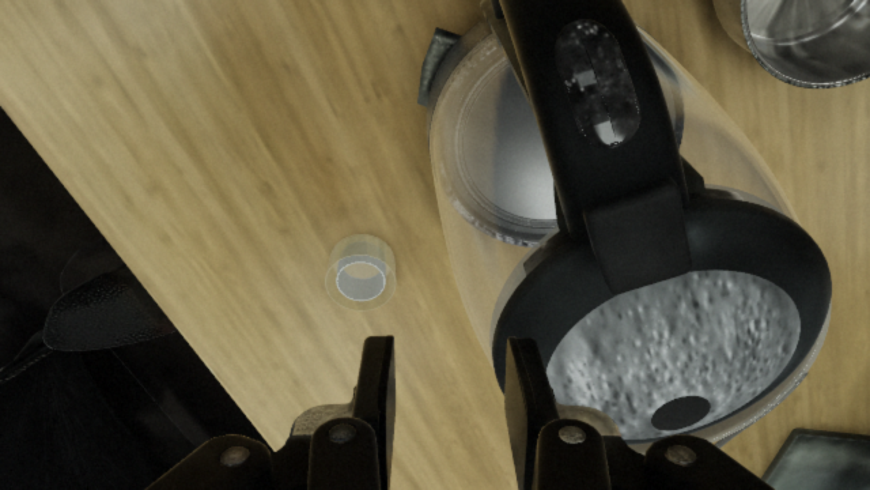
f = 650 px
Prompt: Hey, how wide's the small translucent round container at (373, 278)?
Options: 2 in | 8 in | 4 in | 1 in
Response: 2 in

